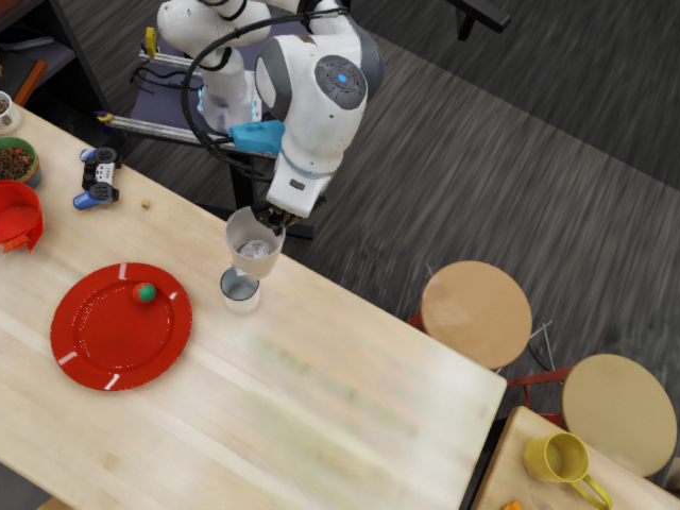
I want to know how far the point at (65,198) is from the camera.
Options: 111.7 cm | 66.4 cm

111.7 cm

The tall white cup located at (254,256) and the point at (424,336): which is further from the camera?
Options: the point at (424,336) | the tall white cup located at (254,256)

the point at (424,336)

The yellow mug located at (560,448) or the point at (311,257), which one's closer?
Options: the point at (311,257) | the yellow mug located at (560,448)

the yellow mug located at (560,448)

